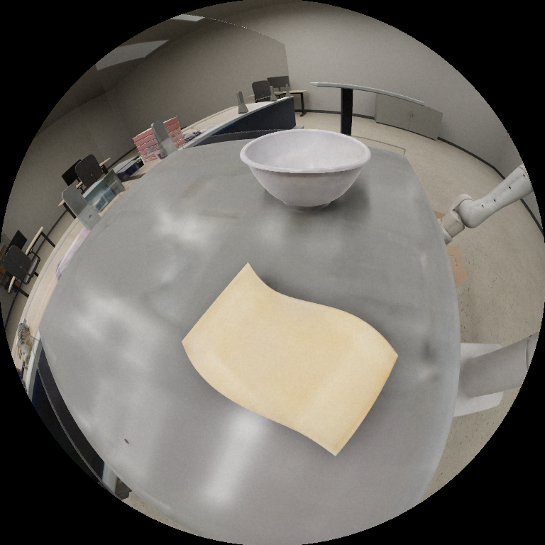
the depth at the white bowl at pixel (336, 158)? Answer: 19 cm.
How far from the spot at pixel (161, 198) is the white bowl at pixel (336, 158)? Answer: 28 cm.
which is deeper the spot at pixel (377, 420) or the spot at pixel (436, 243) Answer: The spot at pixel (436, 243).
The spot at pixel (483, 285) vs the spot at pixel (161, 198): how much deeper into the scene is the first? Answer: 58 cm.
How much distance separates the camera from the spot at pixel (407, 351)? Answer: 11 cm.
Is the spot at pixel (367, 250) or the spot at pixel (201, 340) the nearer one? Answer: The spot at pixel (201, 340).
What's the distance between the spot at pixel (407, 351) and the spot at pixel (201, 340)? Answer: 14 cm.
